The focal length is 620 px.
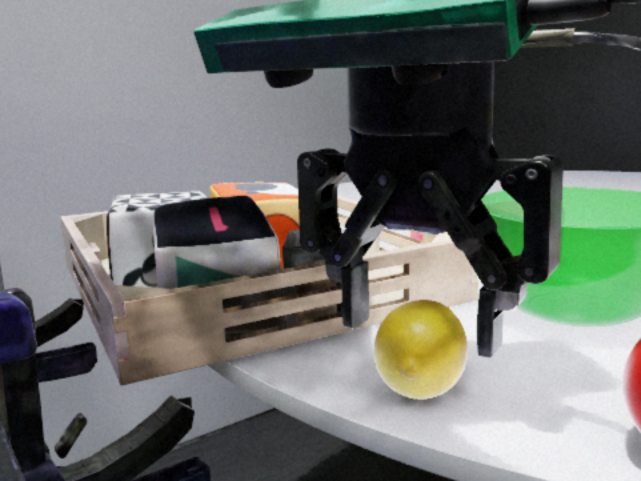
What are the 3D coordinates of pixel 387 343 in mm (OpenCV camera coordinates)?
(36, 56, 337)

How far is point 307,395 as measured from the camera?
36.1 cm

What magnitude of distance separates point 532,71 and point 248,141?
0.722m

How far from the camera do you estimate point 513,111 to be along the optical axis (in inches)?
60.97

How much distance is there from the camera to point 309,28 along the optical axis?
230mm

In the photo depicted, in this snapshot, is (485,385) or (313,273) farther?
(313,273)

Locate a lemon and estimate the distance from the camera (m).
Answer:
(416,349), 0.326 m

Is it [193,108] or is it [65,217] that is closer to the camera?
[65,217]

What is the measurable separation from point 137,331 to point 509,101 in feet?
4.526

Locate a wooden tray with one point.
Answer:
(187, 341)

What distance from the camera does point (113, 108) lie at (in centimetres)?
136.3

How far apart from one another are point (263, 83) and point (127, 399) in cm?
85.5

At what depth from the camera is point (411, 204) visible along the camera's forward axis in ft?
1.061

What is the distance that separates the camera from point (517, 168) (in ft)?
0.940

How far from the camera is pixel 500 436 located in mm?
314

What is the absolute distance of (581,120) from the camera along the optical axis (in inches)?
55.02

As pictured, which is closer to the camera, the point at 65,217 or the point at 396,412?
the point at 396,412

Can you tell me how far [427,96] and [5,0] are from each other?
3.959 ft

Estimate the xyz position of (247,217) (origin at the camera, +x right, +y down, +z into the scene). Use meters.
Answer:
(-0.052, -0.016, 0.435)
